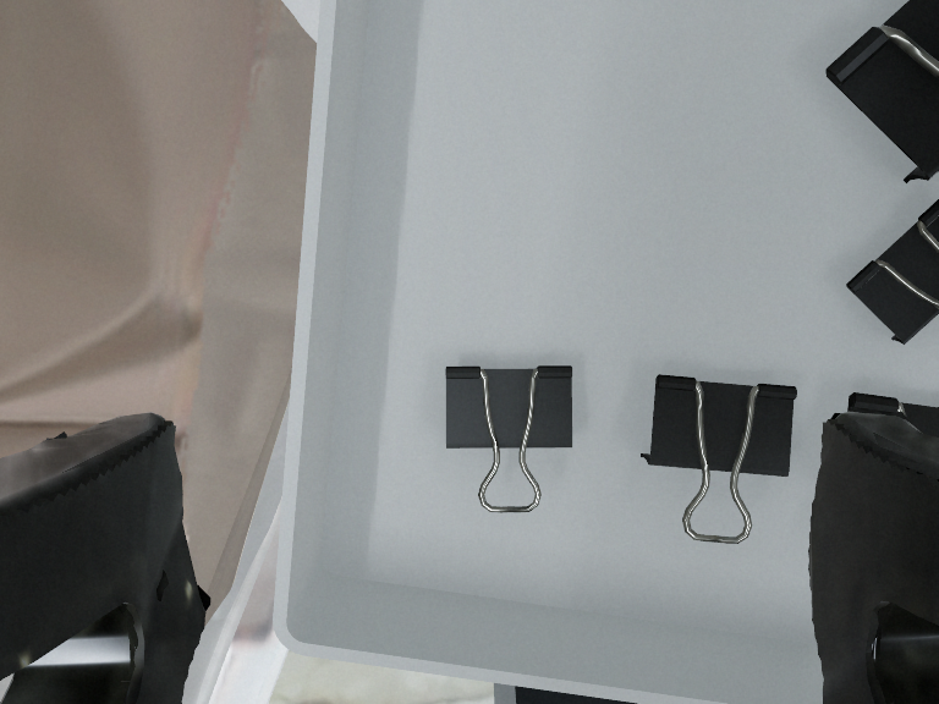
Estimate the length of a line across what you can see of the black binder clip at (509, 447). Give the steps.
Real span ~ 2.1 cm
Endpoints: (508, 369), (510, 511)
Apparent span = sqrt((510 - 508)**2 + (511 - 369)**2) = 142 px
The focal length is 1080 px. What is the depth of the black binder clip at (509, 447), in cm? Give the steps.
Distance = focal length * real span / apparent span = 1080 * 2.1 / 142 = 16.0 cm
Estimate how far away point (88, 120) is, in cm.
26.4
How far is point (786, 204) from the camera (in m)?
0.16
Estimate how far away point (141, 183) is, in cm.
27.9
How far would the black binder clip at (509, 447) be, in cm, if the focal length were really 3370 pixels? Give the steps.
Distance = focal length * real span / apparent span = 3370 * 2.1 / 142 = 49.8 cm
